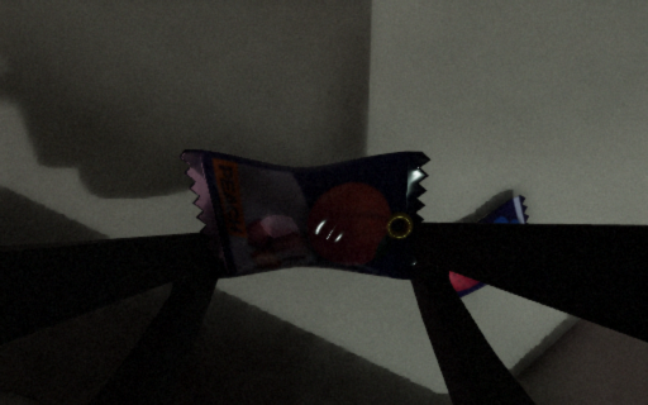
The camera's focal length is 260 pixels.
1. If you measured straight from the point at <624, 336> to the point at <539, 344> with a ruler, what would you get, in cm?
3.7 centimeters
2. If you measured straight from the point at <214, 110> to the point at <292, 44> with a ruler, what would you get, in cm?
4.4 centimeters
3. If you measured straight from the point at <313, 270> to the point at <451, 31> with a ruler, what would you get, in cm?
12.4 centimeters
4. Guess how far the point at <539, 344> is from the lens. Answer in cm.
15.4 centimeters
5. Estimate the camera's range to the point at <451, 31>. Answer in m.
0.105 meters
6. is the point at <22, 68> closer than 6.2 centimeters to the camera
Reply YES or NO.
NO
